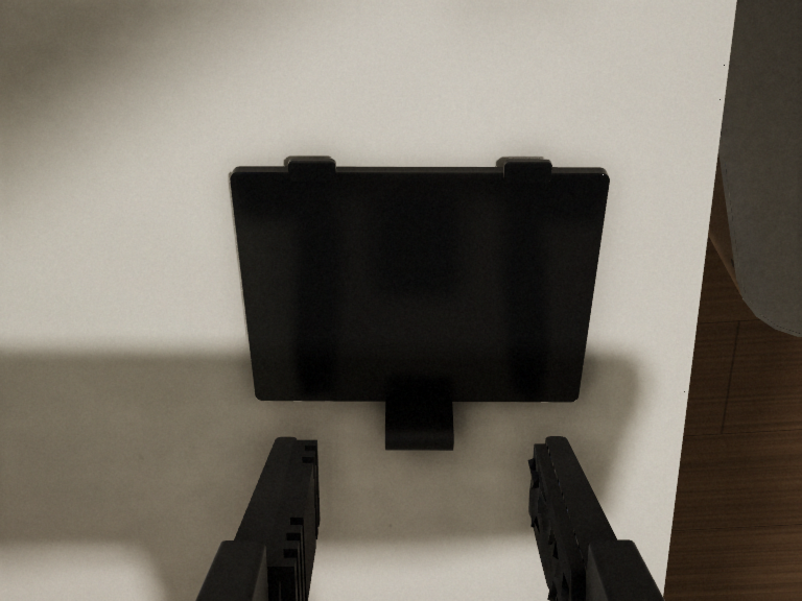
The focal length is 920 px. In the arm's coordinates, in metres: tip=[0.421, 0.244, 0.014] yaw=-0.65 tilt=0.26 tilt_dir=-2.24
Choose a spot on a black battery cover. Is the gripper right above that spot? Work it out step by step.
Black battery cover: pixel (500, 305)
Spot straight below the gripper: (420, 448)
Offset right in the image ~ 0.014 m
Offset up in the image ~ 0.027 m
Image right, in the arm's axes = (cos(yaw), sin(yaw)) = (cos(-0.65), sin(-0.65)) = (0.796, -0.605)
Image up, in the arm's axes = (-sin(yaw), cos(yaw)) = (0.605, 0.796)
Move = offset right * image right + offset up * image up = 0.014 * (0.796, -0.605) + 0.027 * (0.605, 0.796) = (0.027, 0.013) m
New position = tip + move = (0.421, 0.244) + (0.027, 0.013) = (0.448, 0.257) m
Distance to move = sqrt(0.027**2 + 0.013**2) = 0.030 m
Lined up (within 0.02 m)? 0.030 >= 0.02, so no
